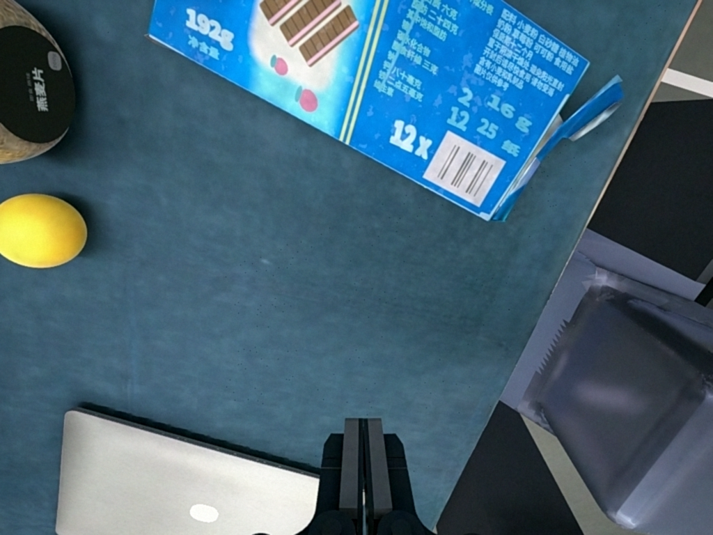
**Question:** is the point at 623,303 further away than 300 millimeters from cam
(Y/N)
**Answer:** Y

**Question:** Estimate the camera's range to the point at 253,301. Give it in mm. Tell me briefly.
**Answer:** Depth: 289 millimeters.

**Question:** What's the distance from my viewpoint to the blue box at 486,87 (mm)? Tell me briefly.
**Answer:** About 184 millimeters from the camera.

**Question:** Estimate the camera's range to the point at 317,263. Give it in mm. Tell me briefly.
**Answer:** That's 274 millimeters.

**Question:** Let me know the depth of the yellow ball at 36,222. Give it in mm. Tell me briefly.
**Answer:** Maybe 221 millimeters.

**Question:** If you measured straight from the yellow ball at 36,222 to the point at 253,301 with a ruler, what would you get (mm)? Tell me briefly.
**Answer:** 146 millimeters

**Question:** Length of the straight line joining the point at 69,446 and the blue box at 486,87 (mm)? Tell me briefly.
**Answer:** Straight line: 463 millimeters.

